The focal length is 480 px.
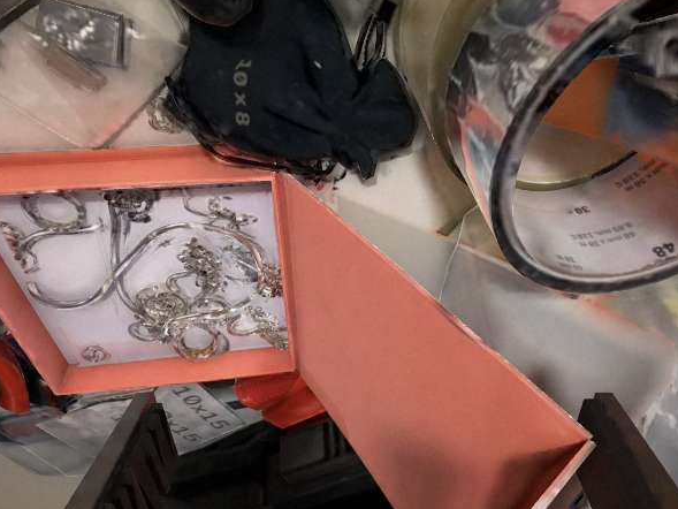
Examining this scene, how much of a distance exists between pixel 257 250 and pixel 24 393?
15.4 cm

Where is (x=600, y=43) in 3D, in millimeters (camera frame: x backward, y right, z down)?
(-88, 49, -40)

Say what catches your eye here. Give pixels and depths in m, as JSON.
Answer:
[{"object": "silver jewelry", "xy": [159, 310], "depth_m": 0.245}, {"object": "silver jewellery", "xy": [252, 279], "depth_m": 0.238}, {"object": "silver chain", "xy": [189, 317], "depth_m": 0.245}]

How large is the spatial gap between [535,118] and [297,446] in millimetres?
223

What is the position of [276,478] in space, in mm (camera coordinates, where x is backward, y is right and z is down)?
(-270, -34, 125)

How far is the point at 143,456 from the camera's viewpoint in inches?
3.99

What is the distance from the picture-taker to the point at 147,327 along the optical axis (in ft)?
0.828

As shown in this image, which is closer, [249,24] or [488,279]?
[249,24]

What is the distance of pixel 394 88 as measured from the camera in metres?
0.177

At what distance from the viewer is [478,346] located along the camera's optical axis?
0.397 ft

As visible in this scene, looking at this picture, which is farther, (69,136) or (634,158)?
(69,136)

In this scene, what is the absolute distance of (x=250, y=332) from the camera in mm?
265

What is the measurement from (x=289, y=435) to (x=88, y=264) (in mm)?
138

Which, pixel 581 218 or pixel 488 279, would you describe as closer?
pixel 581 218

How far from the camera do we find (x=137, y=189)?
20.2 cm

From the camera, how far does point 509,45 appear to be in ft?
0.357

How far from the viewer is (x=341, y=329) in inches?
7.52

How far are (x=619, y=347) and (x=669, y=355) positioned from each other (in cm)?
1.6
